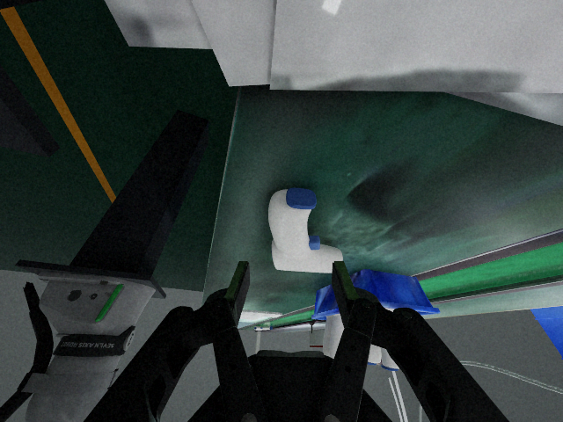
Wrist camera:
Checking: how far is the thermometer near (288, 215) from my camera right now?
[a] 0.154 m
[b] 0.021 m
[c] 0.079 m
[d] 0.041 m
[a]
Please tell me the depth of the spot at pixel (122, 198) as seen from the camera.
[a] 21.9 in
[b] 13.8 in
[a]
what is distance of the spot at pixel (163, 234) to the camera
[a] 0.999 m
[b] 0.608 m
[b]
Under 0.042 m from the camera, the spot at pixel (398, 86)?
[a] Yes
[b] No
[b]
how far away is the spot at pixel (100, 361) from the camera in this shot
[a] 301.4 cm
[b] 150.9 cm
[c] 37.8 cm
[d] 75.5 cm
[c]
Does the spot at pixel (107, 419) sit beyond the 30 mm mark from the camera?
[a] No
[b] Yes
[b]
